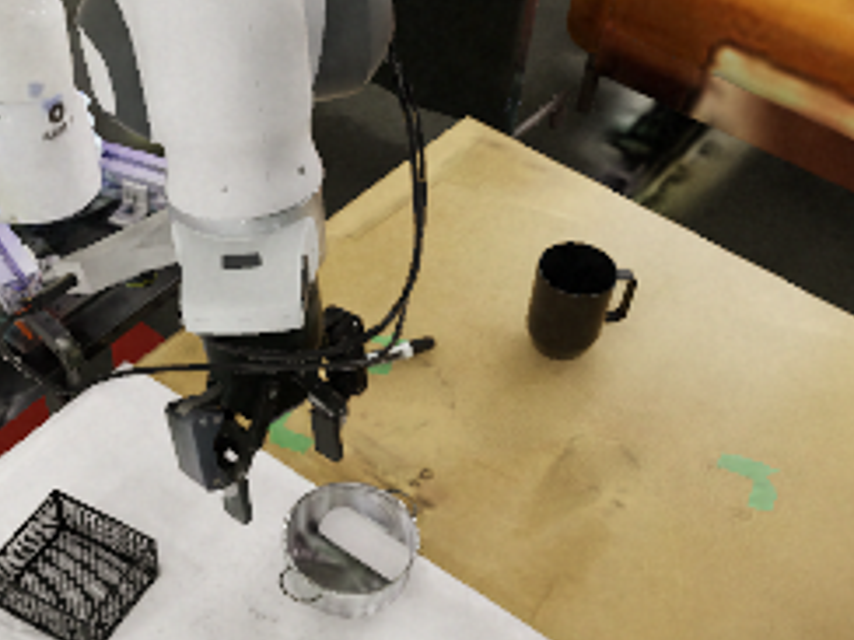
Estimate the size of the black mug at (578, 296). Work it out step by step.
True size ~ 12.2 cm
Opposite edges: (558, 359), (595, 248)
Size in the image = sqrt((595 - 558)**2 + (359 - 248)**2) = 117 px
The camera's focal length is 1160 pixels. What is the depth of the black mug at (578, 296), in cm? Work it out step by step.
Distance from the camera = focal length * true size / size in the image = 1160 * 12.2 / 117 = 121.0 cm
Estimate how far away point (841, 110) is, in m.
2.24
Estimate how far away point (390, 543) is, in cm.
106.7
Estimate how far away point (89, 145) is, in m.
1.26
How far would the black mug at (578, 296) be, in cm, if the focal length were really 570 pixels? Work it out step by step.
Distance from the camera = focal length * true size / size in the image = 570 * 12.2 / 117 = 59.4 cm
